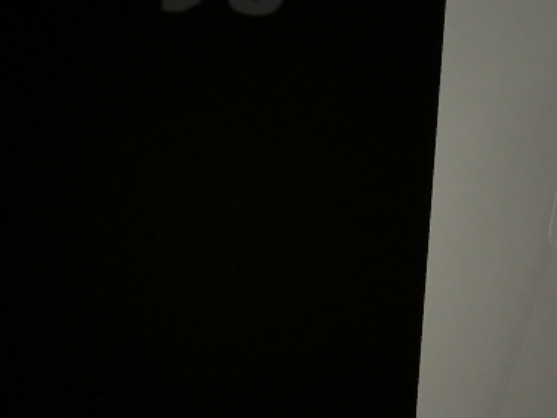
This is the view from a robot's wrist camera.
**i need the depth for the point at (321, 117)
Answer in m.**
Maybe 0.090 metres.

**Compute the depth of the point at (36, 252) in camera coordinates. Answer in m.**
Somewhere near 0.090 metres.

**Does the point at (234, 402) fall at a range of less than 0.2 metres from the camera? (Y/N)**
Y

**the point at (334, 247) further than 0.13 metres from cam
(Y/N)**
N

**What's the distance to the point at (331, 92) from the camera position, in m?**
The camera is 0.089 metres from the point at (331, 92).

